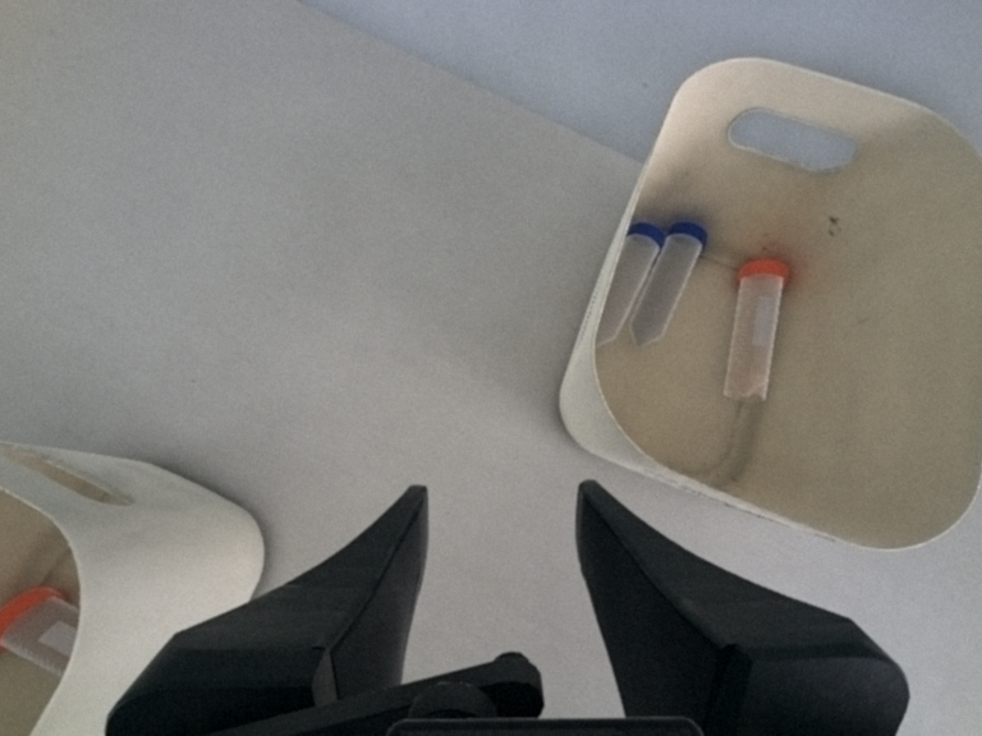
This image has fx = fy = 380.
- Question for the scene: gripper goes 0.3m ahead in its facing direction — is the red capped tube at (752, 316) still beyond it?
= No.
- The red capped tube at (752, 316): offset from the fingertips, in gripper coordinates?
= Right: 0.207m, up: 0.036m, forward: 0.203m.
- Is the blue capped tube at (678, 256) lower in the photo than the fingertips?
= No.
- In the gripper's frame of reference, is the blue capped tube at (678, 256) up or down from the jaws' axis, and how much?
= Up: 0.084m.
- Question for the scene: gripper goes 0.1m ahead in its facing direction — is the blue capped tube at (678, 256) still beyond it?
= Yes.
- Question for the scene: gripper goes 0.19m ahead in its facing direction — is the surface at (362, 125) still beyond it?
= Yes.
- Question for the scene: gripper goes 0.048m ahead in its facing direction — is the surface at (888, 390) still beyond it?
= Yes.
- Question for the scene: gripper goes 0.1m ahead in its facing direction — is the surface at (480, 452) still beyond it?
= Yes.
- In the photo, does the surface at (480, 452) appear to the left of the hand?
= Yes.
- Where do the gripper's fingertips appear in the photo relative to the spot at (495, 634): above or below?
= Above.
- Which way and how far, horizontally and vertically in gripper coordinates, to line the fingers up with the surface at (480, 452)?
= Left: 0.014m, down: 0.071m.
